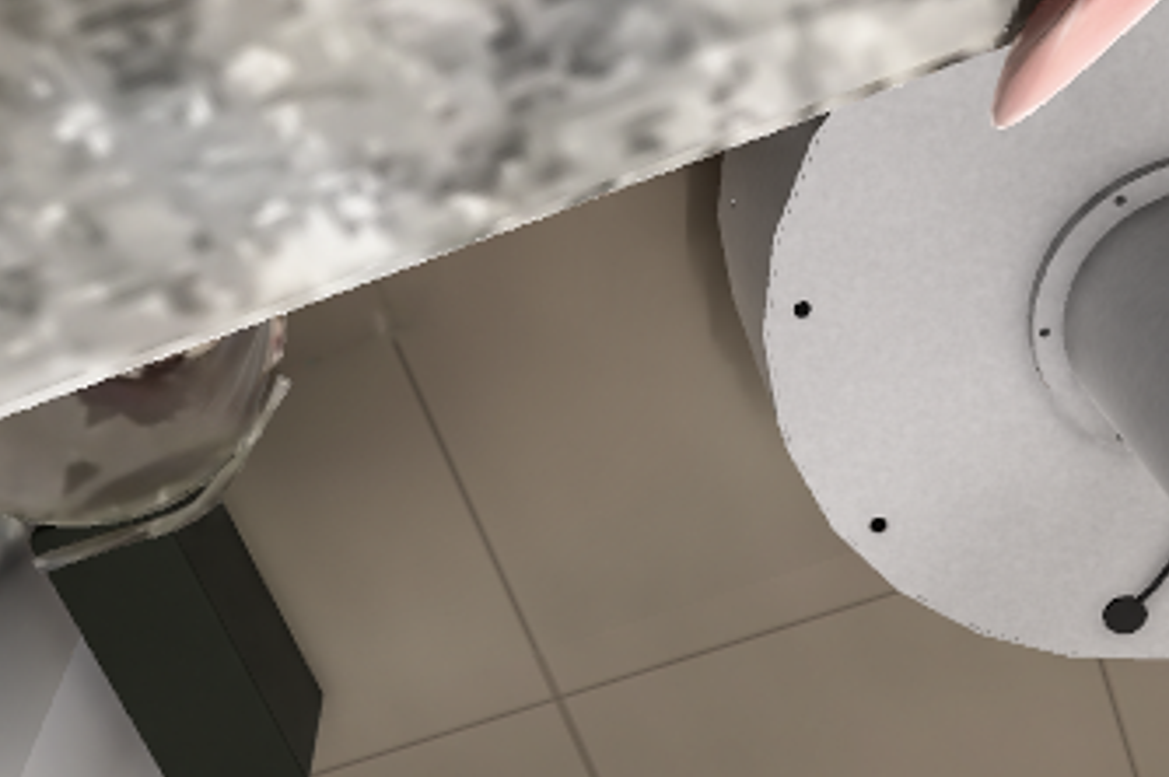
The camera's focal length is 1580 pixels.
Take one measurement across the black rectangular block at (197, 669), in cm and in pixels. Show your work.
Actual size ≈ 16.0 cm
Endpoints: (122, 709), (286, 624)
Size in the image = √((286 - 122)² + (709 - 624)²) = 185 px
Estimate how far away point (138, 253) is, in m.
0.167
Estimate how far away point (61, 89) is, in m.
0.161
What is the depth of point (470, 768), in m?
1.424
